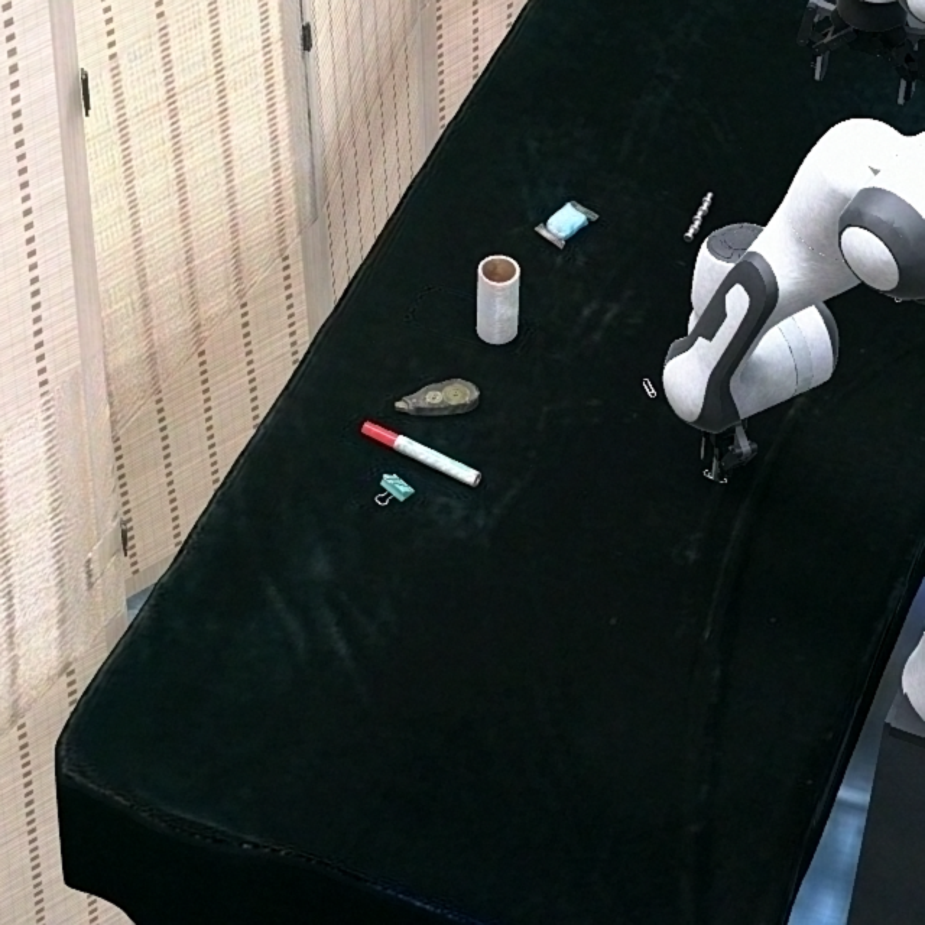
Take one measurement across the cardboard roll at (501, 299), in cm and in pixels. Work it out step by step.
True size ~ 4.7 cm
Opposite edges: (476, 299), (518, 300)
Size in the image = sqrt((518 - 476)**2 + (300 - 299)**2) = 42 px
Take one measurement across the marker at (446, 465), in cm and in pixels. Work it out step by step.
True size ~ 10.3 cm
Opposite edges: (395, 440), (479, 481)
Size in the image = sqrt((479 - 395)**2 + (481 - 440)**2) = 93 px
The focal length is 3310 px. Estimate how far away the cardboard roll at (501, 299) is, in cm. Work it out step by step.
Depth = focal length * true size / size in the image = 3310 * 4.7 / 42 = 370.4 cm
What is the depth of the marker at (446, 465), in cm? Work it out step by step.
Depth = focal length * true size / size in the image = 3310 * 10.3 / 93 = 366.6 cm
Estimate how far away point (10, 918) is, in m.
3.766
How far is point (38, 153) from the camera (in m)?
2.970
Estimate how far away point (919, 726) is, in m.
3.363
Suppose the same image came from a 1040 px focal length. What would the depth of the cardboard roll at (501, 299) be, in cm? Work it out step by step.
Depth = focal length * true size / size in the image = 1040 * 4.7 / 42 = 116.4 cm
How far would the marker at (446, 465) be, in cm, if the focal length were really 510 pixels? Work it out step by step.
Depth = focal length * true size / size in the image = 510 * 10.3 / 93 = 56.5 cm
